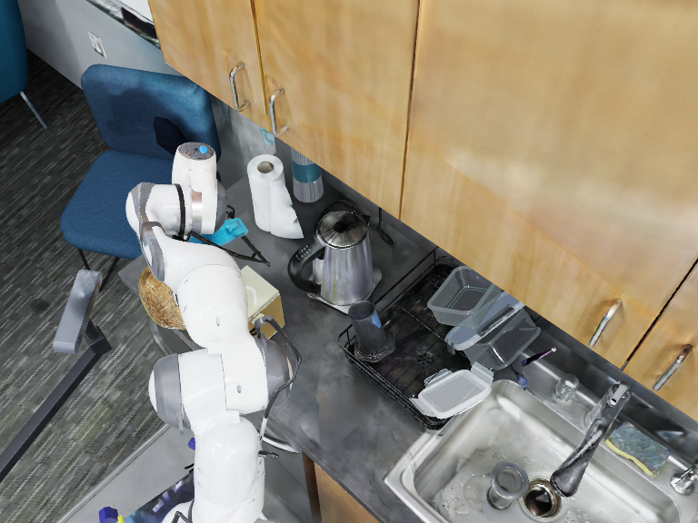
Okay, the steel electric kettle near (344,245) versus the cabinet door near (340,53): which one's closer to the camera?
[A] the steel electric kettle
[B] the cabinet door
[B] the cabinet door
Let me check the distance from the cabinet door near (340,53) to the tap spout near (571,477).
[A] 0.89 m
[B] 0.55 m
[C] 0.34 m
[A] 0.89 m
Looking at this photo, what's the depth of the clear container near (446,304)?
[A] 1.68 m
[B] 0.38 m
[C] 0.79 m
[A] 1.68 m
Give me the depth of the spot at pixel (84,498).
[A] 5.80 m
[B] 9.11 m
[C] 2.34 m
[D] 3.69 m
[C] 2.34 m
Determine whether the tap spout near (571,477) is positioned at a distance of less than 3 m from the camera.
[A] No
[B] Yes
[B] Yes
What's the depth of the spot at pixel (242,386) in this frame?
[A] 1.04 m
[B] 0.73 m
[A] 1.04 m
